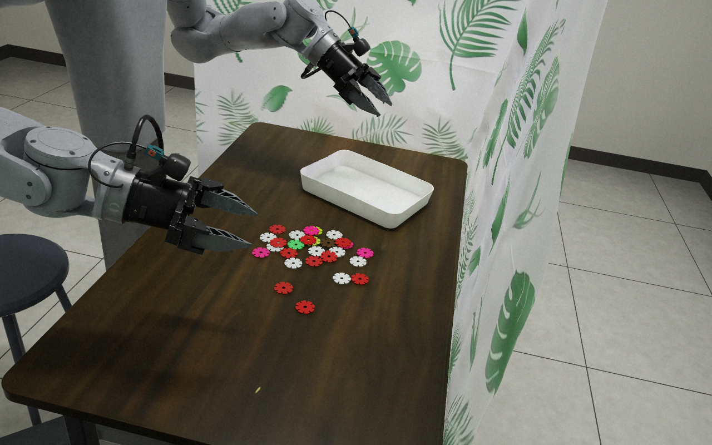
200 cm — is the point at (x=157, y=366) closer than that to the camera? yes
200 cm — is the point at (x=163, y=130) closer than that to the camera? yes
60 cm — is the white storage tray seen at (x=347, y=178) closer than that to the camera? no
